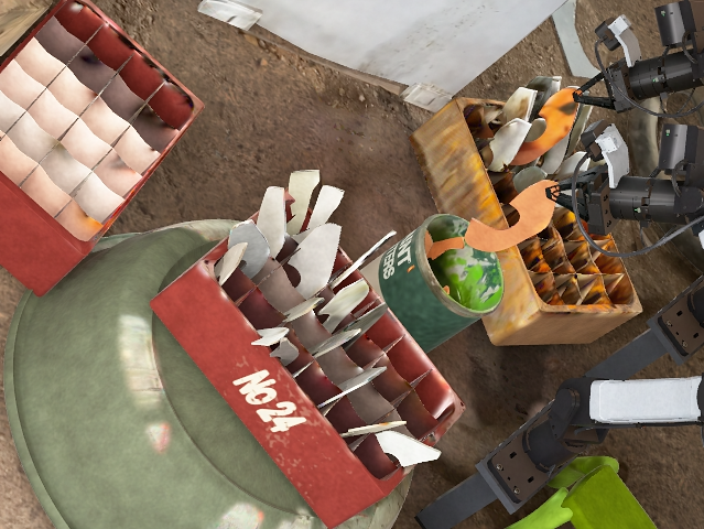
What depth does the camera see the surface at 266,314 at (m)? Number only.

3.43

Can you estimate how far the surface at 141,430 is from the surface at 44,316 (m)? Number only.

0.25

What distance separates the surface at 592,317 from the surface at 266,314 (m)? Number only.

0.84

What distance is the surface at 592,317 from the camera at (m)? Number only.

4.12

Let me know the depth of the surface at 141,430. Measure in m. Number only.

3.36

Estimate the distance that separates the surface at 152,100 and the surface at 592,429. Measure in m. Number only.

0.75

